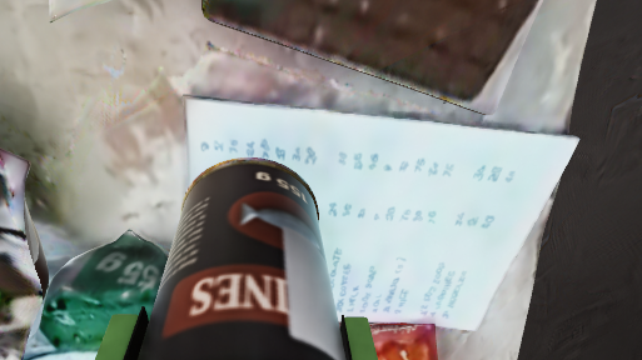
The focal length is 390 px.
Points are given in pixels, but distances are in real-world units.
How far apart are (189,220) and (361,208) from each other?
0.414ft

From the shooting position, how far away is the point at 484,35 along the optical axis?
0.581 feet

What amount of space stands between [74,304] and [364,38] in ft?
0.69

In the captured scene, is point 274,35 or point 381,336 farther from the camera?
point 381,336

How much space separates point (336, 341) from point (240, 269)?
2.8cm

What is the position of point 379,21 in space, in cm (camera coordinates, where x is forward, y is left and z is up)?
(16.7, -2.4, 6.7)

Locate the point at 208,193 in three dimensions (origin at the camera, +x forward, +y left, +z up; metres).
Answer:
(0.127, 0.038, -0.004)

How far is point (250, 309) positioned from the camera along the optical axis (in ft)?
0.28

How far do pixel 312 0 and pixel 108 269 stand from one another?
7.18 inches

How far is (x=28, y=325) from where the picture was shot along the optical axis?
0.19 m

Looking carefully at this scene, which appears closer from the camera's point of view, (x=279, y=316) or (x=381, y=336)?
(x=279, y=316)

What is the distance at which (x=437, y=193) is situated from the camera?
0.23 meters

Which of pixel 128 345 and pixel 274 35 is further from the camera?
pixel 274 35

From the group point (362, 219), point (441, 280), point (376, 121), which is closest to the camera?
point (376, 121)

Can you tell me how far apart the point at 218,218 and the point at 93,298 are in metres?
0.15

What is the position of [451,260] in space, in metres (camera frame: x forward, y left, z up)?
(0.260, -0.080, -0.050)

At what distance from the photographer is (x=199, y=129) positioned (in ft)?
0.63

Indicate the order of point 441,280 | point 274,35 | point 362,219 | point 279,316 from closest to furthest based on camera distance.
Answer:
point 279,316
point 274,35
point 362,219
point 441,280

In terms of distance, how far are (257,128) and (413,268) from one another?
139 mm

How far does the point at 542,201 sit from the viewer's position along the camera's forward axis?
0.24 metres

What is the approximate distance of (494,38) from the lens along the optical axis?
0.585ft

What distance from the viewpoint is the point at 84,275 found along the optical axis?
0.684ft

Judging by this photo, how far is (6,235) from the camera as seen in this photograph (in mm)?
162
